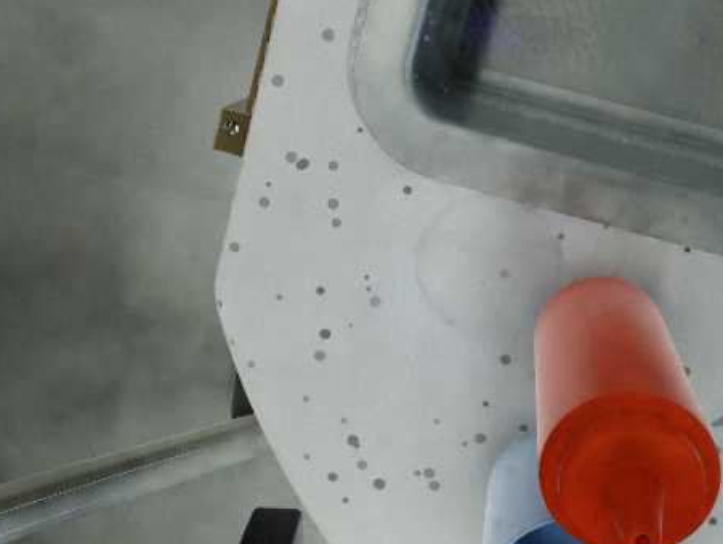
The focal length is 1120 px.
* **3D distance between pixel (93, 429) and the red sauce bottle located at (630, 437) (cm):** 77.3
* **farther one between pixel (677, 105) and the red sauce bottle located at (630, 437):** pixel (677, 105)
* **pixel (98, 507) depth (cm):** 78.2
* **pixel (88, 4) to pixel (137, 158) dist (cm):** 12.1
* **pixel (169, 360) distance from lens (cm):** 90.8
